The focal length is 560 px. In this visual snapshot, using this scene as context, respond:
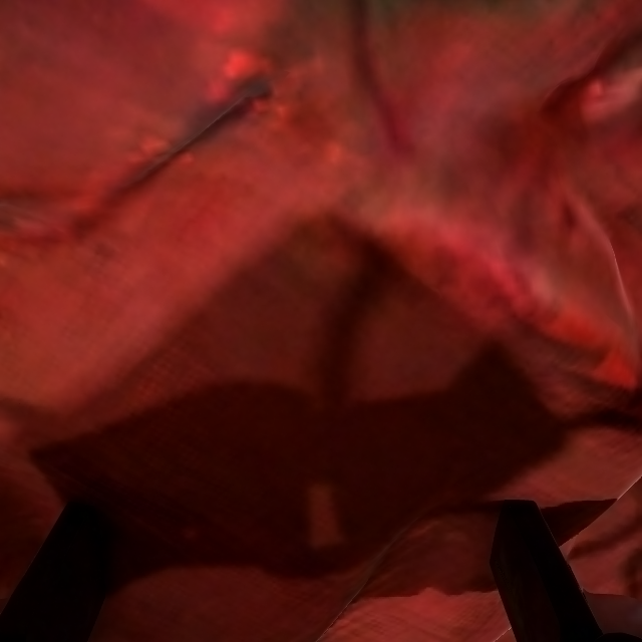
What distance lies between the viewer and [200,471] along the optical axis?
0.350ft

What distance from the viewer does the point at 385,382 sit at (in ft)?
0.325

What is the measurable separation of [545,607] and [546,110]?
8.6cm

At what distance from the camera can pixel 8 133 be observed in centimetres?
6.6

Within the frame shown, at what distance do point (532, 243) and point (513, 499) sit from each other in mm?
59

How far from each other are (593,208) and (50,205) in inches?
3.43

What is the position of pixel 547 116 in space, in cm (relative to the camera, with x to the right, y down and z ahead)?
(4.0, -3.6, 9.9)

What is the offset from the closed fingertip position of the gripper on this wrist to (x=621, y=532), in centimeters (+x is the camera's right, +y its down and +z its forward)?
(8.9, 1.9, 1.9)

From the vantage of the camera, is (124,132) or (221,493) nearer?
(124,132)

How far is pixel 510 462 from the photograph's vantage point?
0.111 metres

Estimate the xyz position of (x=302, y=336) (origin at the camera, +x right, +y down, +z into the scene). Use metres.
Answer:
(-0.003, 0.003, 0.096)

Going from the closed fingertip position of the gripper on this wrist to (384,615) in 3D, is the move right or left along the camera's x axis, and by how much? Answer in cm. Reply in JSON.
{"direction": "right", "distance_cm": 2.0}

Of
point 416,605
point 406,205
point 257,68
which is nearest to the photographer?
point 257,68

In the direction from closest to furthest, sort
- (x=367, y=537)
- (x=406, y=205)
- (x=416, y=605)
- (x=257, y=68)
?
(x=257, y=68) → (x=406, y=205) → (x=367, y=537) → (x=416, y=605)

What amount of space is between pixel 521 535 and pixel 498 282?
0.053 meters

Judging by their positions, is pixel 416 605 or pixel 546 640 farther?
pixel 416 605

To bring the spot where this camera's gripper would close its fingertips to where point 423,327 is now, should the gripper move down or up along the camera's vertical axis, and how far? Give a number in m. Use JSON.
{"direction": "up", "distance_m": 0.039}

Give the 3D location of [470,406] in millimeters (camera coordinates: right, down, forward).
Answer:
(27, 15, 101)

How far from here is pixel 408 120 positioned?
90mm

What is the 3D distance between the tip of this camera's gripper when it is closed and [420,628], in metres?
0.048

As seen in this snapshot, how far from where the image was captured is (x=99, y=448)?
10.6 cm

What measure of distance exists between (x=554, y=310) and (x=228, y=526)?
0.242ft

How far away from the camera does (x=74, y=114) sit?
66mm

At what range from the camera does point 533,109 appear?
0.095 m

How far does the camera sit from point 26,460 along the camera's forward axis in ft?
0.365

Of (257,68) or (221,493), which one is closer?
(257,68)

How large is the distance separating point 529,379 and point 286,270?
0.045 m
